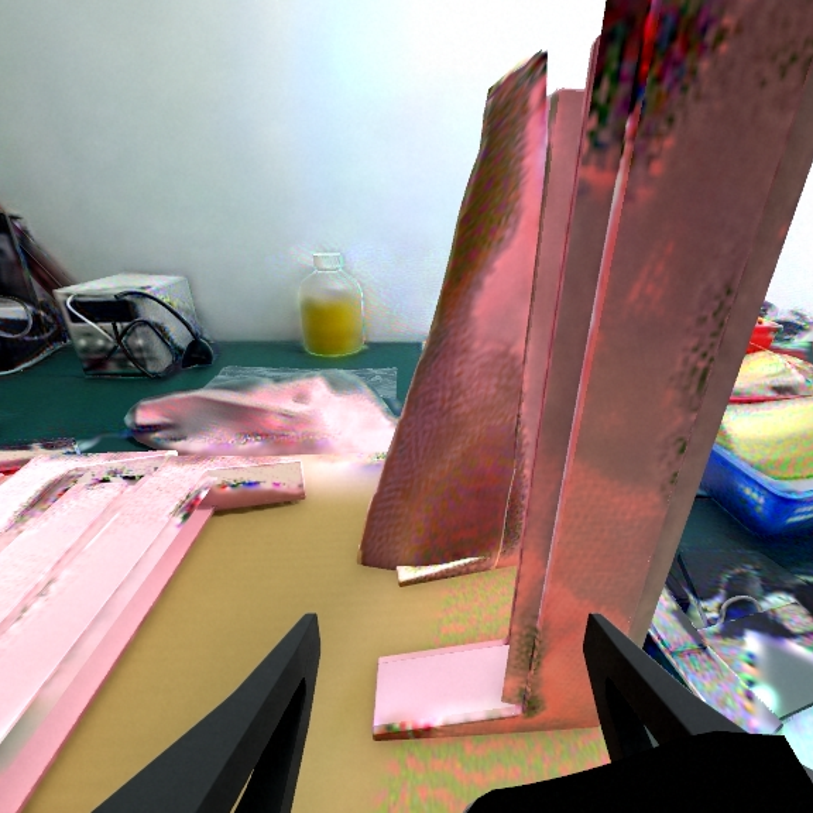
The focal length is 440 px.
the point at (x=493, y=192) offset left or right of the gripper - 1.0 inches right
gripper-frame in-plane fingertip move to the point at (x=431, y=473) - 0.2 inches left / 1.6 inches down
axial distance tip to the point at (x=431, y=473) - 5.9 inches
